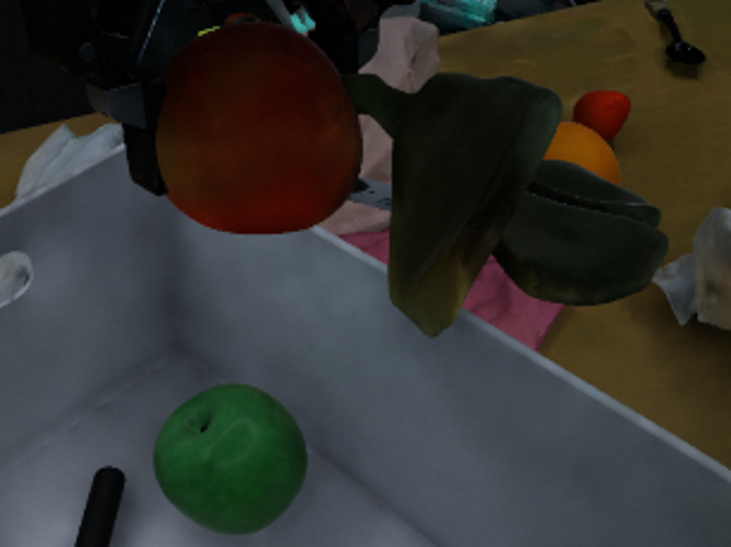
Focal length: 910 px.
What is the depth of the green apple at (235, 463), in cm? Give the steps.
True span ~ 7.7 cm
Edges: (179, 407), (284, 512)
Apparent span = sqrt((284 - 179)**2 + (512 - 407)**2) = 148 px
Depth = focal length * true span / apparent span = 910 * 7.7 / 148 = 47.3 cm
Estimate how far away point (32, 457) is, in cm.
54.2
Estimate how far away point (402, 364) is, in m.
0.432
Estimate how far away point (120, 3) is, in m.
0.289
